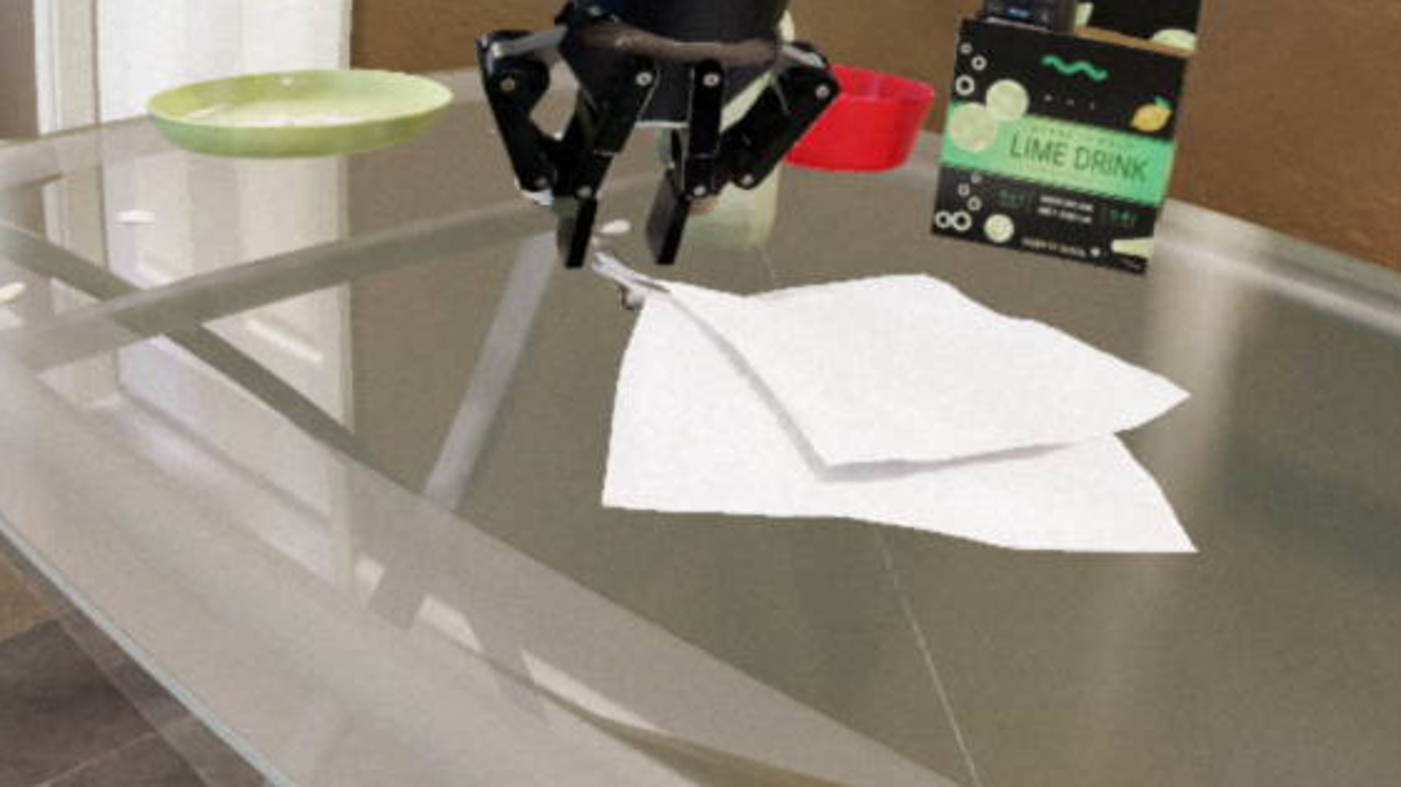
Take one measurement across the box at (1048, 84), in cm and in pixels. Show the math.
Real size ≈ 11.2 cm
Opposite edges: (954, 66), (1183, 112)
Apparent size = √((1183 - 954)² + (112 - 66)²) = 234 px
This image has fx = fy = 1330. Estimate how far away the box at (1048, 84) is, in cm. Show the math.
Distance = focal length × real size / apparent size = 1330 × 11.2 / 234 = 63.7 cm
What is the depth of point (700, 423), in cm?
38.2
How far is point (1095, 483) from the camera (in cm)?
40.4
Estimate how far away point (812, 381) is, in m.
0.40
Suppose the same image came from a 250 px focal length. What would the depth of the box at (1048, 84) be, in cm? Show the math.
Distance = focal length × real size / apparent size = 250 × 11.2 / 234 = 12.0 cm
